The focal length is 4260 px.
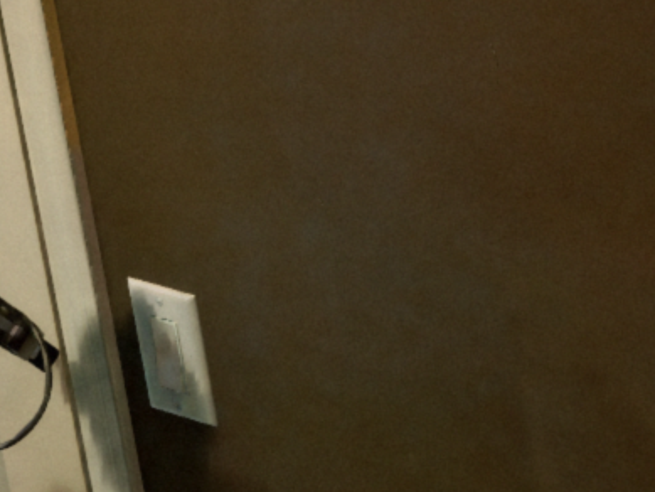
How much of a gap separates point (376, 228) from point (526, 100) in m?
0.218

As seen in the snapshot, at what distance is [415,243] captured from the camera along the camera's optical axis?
125.96 inches

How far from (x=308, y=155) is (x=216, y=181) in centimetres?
11.4

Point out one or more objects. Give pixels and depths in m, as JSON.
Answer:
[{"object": "light switch", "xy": [165, 371], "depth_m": 3.456}]

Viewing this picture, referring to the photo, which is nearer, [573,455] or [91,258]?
[573,455]

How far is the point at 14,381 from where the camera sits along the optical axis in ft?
11.848

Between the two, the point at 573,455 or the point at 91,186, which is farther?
the point at 91,186

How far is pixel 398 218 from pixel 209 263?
9.03 inches

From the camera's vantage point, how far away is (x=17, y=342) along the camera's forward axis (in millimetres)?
3380

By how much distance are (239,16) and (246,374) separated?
1.082ft

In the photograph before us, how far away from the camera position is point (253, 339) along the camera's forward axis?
3.377 meters

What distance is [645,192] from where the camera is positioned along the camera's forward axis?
9.885 feet

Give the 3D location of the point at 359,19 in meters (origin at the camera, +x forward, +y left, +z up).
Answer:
(3.135, -0.024, 0.167)

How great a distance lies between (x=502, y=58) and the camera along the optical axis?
3051 millimetres

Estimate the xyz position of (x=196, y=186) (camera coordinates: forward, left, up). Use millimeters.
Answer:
(3343, 103, 47)

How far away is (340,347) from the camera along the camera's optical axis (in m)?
3.309

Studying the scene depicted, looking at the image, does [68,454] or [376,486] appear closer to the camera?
[376,486]

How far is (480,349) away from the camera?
3.201 m
